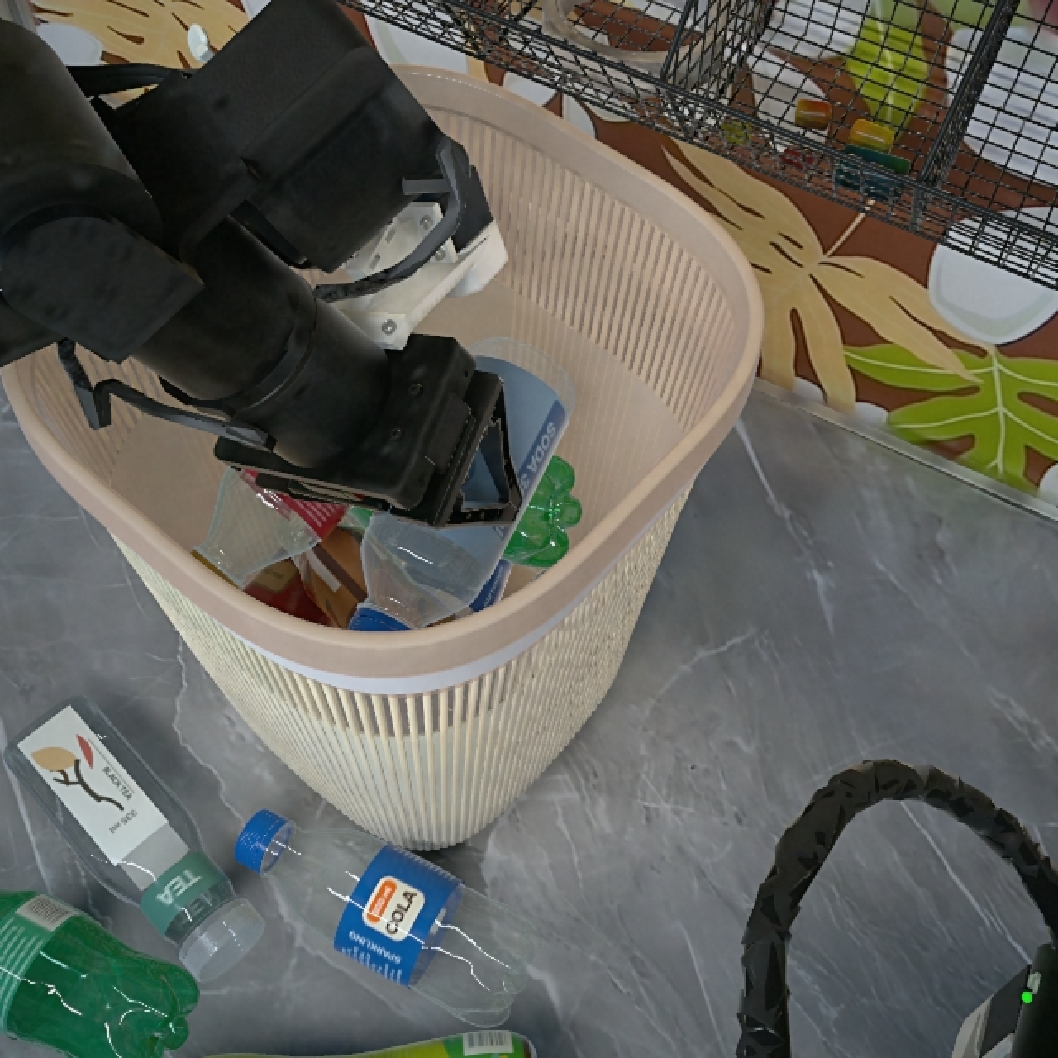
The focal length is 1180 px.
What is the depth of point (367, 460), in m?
0.433
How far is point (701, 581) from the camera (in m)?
0.723
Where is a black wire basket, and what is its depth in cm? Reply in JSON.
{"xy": [1002, 9], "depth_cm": 42.5}
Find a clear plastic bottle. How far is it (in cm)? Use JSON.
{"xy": [486, 971], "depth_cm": 54.8}
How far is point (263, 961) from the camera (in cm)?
59.8
